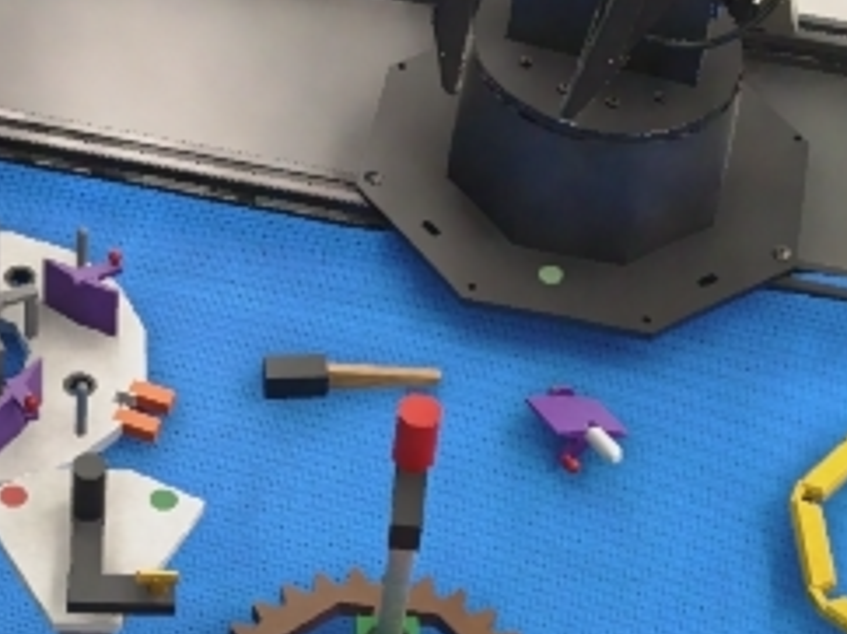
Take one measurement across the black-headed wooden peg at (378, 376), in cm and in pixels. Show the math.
Actual span ~ 8.1 cm
Edge pixels: (262, 376), (441, 376)
Span in the image = 441 - 262 = 179 px
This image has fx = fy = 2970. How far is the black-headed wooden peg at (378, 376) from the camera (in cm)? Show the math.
Distance = focal length * actual span / span in the image = 2970 * 8.1 / 179 = 134.4 cm
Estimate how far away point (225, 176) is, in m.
1.38
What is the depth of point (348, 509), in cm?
126.9
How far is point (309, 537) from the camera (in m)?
1.26
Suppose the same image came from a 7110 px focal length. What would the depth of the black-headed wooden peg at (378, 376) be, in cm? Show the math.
Distance = focal length * actual span / span in the image = 7110 * 8.1 / 179 = 321.7 cm
